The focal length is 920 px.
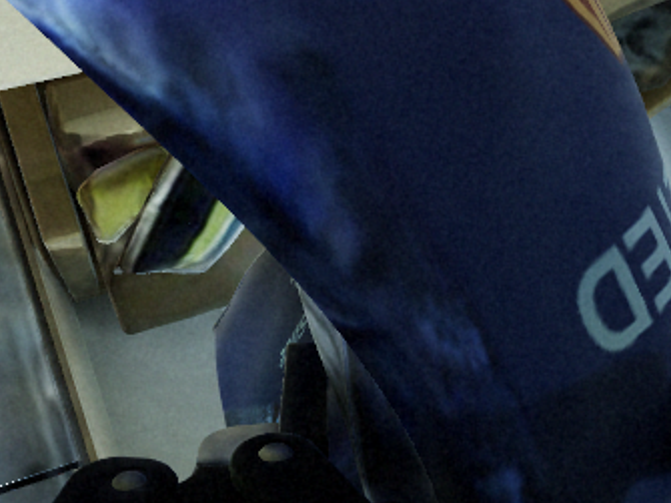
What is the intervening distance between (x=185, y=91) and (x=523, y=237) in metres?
0.050

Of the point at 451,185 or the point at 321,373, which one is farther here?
the point at 321,373

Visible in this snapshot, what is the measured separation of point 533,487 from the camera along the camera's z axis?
0.114 m

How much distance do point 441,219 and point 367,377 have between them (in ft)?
0.097

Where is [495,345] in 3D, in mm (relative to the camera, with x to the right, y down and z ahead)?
(20, 12, 114)

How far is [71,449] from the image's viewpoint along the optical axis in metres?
1.965

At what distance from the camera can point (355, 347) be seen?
110mm

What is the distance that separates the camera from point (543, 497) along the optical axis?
0.115 meters

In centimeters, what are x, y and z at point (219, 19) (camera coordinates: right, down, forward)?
(-1.2, -2.4, 9.8)

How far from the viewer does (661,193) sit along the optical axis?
158mm

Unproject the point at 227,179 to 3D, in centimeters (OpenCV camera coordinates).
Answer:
(-1.2, -0.8, 10.2)

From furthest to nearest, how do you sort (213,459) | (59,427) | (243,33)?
(59,427) > (213,459) > (243,33)

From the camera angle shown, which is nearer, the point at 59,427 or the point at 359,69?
the point at 359,69

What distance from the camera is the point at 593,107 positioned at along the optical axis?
0.142 metres

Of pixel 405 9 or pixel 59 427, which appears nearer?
pixel 405 9

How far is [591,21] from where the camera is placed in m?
0.152

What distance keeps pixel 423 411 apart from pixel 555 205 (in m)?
0.037

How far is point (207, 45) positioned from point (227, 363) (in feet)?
0.729

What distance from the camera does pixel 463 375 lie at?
0.109 metres

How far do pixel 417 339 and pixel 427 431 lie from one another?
13 millimetres

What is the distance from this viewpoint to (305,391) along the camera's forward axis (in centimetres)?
14.4

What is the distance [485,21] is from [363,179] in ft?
0.121

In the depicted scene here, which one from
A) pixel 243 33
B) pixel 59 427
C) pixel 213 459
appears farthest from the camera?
pixel 59 427
